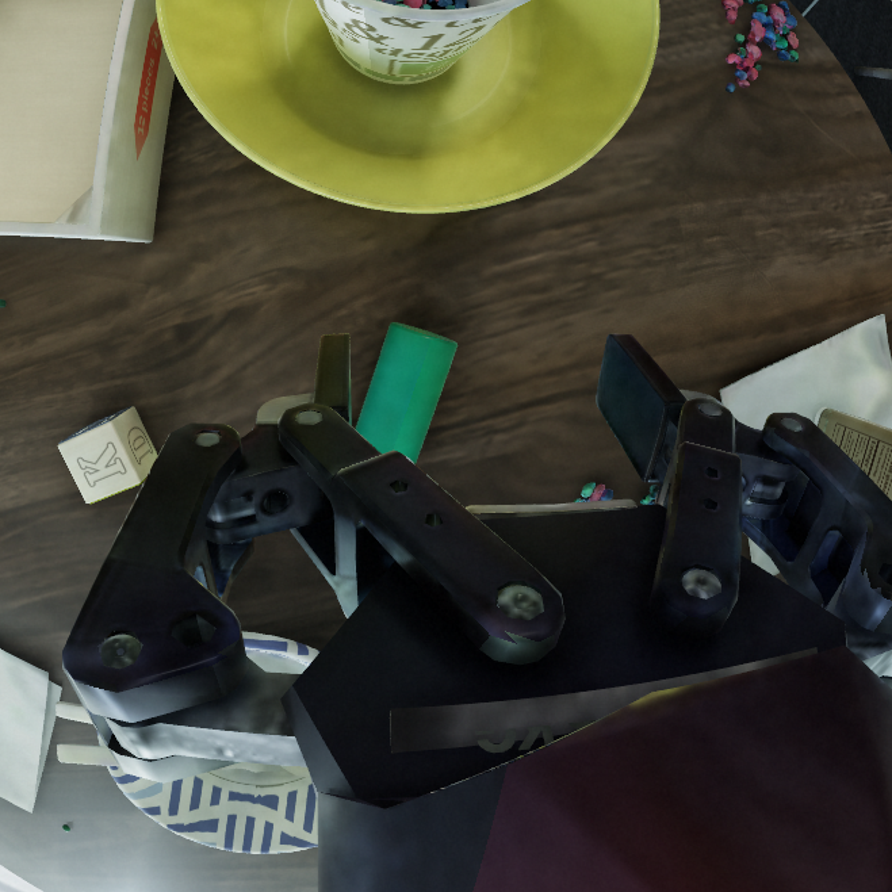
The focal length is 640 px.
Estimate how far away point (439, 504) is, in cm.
9.0
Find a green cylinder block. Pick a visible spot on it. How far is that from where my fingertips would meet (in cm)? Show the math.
Where the fingertips would meet: pixel (474, 356), depth ≈ 16.9 cm
Green cylinder block: pixel (385, 421), depth ≈ 25.0 cm
Ahead = object depth - fingertip depth = 25.0 - 16.9 = 8.1 cm
Right of the fingertips ≈ -2.0 cm
Down from the fingertips ≈ 1.7 cm
Distance = √(ahead² + right² + down²) = √(8.1² + (-2.0)² + 1.7²) = 8.5 cm
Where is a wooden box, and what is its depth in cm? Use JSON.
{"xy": [16, 118], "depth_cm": 24.2}
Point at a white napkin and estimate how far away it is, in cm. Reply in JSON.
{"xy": [10, 699], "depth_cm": 31.0}
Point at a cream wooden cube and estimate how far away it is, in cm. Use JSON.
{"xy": [127, 446], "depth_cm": 25.6}
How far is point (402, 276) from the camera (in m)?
0.264
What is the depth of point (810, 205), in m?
0.251
